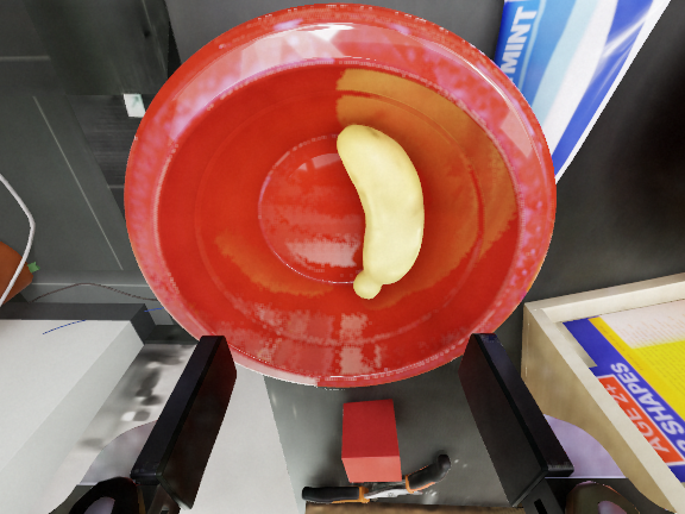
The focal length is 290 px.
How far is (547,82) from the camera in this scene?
0.106 metres

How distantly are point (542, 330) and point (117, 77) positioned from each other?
105.5 centimetres

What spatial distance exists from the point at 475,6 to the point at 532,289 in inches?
6.44

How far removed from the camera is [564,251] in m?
0.178

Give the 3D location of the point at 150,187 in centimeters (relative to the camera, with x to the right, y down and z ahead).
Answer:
(-6.9, -2.5, 10.2)

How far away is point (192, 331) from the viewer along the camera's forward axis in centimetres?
14.3

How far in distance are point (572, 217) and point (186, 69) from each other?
7.79 inches

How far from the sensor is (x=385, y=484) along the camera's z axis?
36.4 cm

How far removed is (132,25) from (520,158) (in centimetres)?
97.8

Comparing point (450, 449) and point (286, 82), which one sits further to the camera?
point (450, 449)

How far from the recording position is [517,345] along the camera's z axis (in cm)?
22.5

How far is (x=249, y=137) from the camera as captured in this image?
0.382 feet

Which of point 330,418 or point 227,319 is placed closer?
point 227,319

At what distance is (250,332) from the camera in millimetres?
159

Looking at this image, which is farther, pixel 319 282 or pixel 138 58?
pixel 138 58

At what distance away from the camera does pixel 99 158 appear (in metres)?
0.862

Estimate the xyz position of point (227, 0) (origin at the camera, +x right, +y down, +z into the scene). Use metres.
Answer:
(-0.047, -0.103, 0.115)

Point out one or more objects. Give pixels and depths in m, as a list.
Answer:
- yellow banana (371, 175): 0.127 m
- red block (368, 445): 0.237 m
